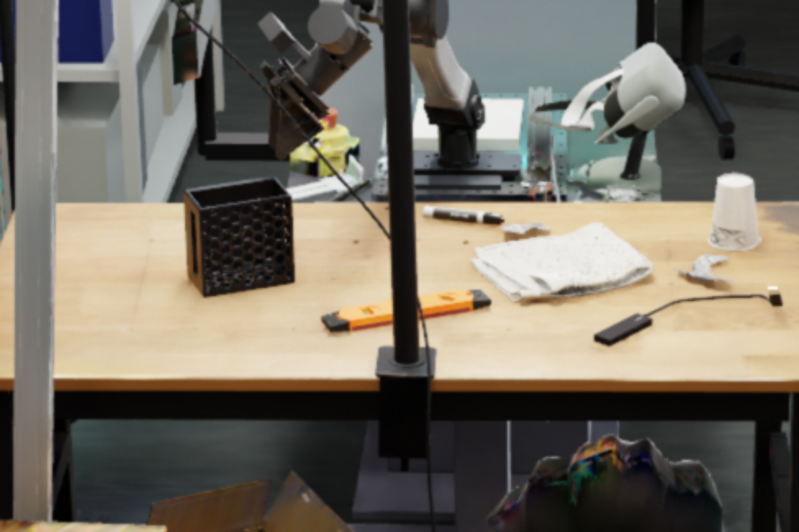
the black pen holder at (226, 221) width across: 0.15 m
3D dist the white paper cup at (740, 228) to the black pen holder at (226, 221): 0.73 m
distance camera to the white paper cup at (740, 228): 4.40 m
